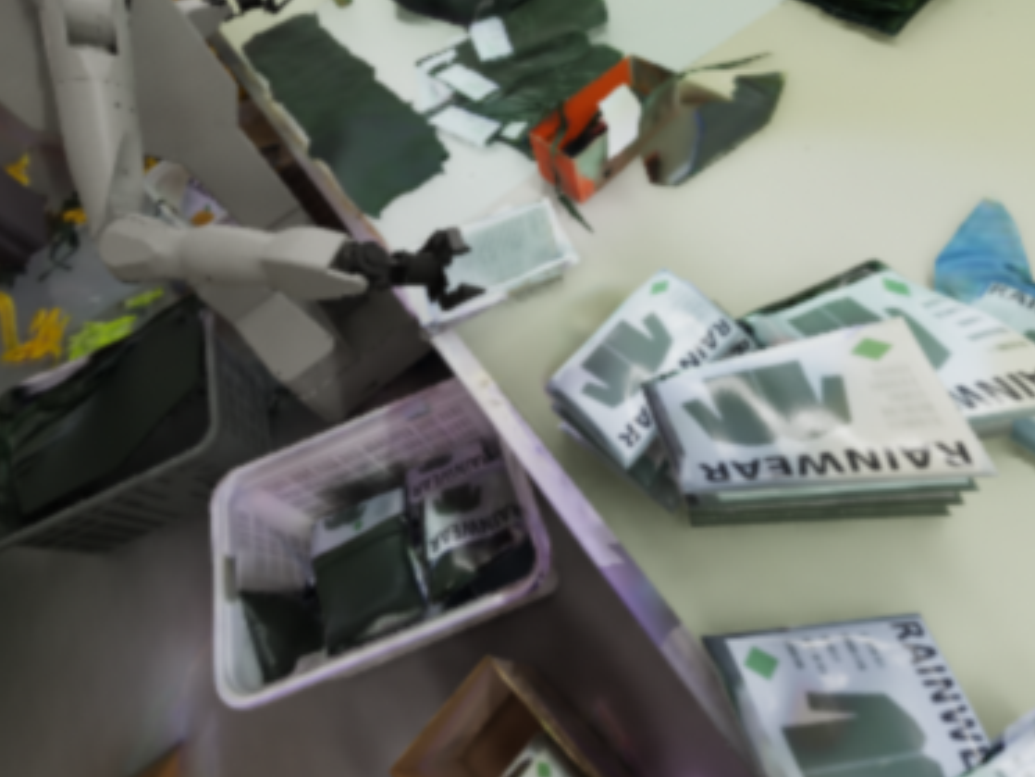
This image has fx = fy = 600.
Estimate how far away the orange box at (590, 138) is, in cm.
122.5
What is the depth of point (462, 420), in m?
1.715
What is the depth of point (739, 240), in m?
1.129
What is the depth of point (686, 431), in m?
0.763
